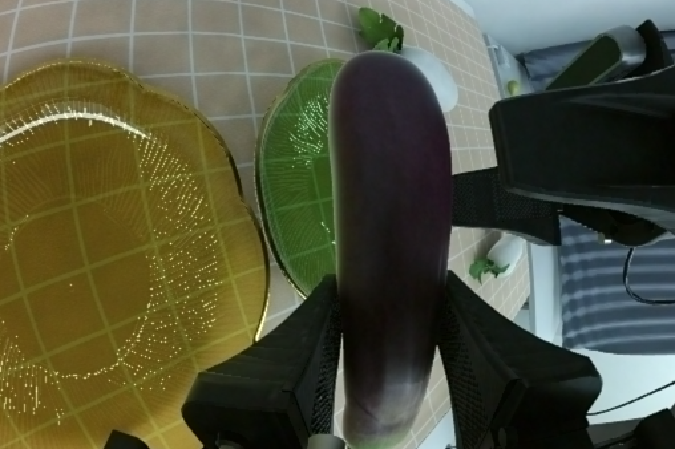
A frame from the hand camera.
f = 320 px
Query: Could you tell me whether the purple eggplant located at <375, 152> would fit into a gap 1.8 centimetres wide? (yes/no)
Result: No
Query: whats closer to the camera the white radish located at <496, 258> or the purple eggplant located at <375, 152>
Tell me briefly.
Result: the purple eggplant
